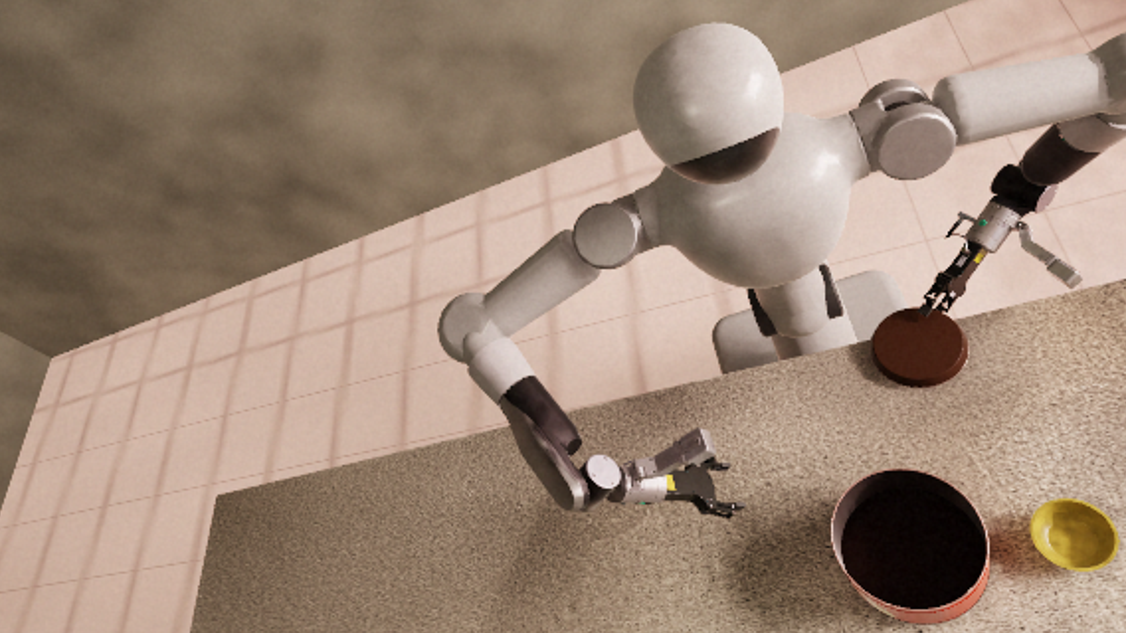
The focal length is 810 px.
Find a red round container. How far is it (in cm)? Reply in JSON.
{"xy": [905, 572], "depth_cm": 126.9}
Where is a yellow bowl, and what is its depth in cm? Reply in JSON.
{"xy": [1077, 537], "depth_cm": 119.1}
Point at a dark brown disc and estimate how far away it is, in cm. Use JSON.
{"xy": [944, 351], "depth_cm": 140.0}
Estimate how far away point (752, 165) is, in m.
1.037
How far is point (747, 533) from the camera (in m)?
1.416
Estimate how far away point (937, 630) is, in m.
1.214
